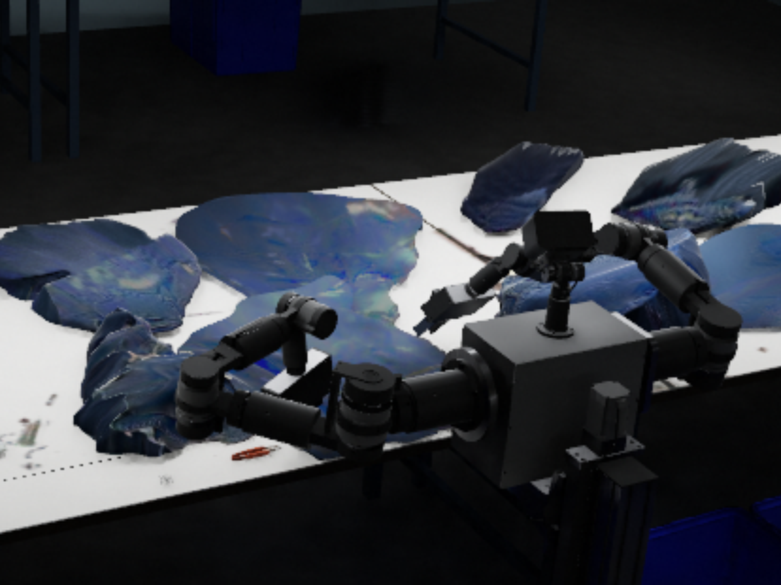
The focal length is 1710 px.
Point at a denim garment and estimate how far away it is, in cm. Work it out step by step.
Position in the image: (327, 244)
Edges: (175, 223), (416, 266)
Apparent size = √((416 - 175)² + (266 - 223)²) = 245 px
Actual size ≈ 59.9 cm
Depth = focal length × actual size / apparent size = 1710 × 59.9 / 245 = 418.1 cm
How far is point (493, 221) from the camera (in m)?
4.412
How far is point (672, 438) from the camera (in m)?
5.320
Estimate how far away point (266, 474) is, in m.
3.215
